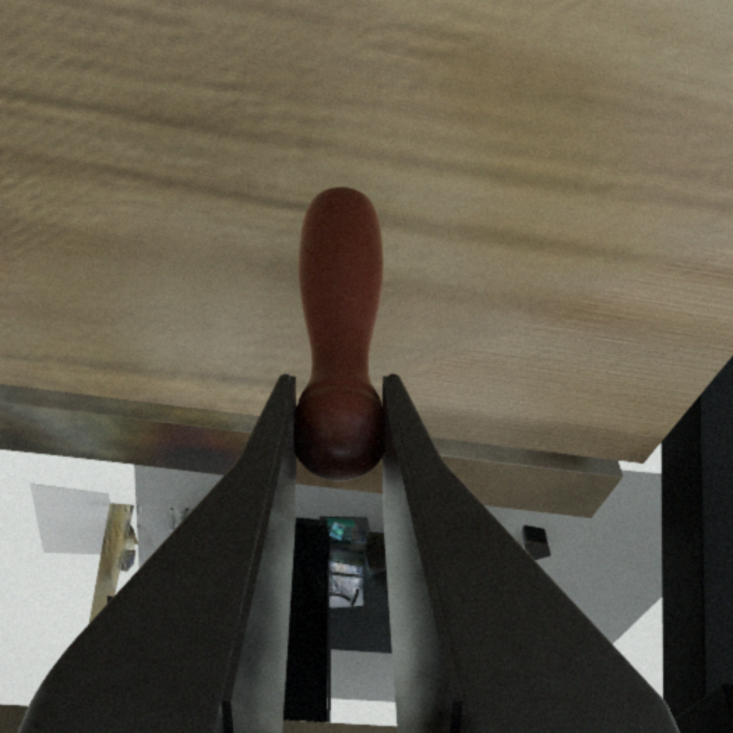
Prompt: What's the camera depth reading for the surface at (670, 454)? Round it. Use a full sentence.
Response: The camera sees the surface at (670, 454) at a depth of 33 cm.

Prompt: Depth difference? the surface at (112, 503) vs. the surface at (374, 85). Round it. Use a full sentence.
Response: Along the viewing axis, the surface at (112, 503) lies beyond the surface at (374, 85) by 145 cm.

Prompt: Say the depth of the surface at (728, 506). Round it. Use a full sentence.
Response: Seen from the camera, the surface at (728, 506) lies at a depth of 30 cm.

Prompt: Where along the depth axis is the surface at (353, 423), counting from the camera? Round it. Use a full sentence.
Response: Relative to the camera, the surface at (353, 423) sits at a depth of 13 cm.

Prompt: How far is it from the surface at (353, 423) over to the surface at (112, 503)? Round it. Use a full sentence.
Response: A straight line from the surface at (353, 423) to the surface at (112, 503) would be 164 cm long.

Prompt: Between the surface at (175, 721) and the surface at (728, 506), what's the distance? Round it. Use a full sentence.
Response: The 3D distance between the surface at (175, 721) and the surface at (728, 506) comes to 28 cm.

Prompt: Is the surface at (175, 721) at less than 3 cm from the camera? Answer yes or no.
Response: no

